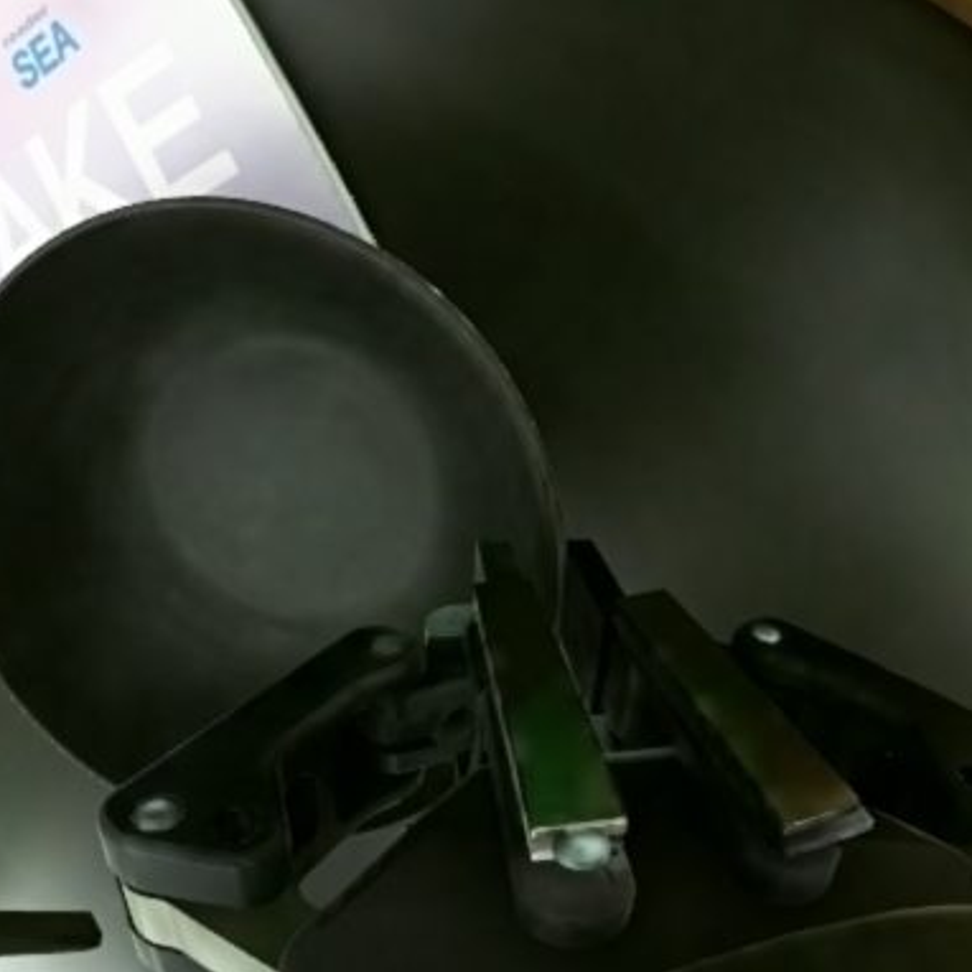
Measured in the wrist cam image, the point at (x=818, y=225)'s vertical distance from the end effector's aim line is 3 inches up.
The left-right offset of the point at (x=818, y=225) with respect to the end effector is 3 inches to the right.
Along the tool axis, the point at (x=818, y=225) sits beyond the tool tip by 2 inches.
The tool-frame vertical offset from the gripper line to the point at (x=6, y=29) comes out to 6 inches up.
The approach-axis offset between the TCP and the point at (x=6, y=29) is 4 inches.
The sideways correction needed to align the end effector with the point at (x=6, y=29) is 6 inches to the left.
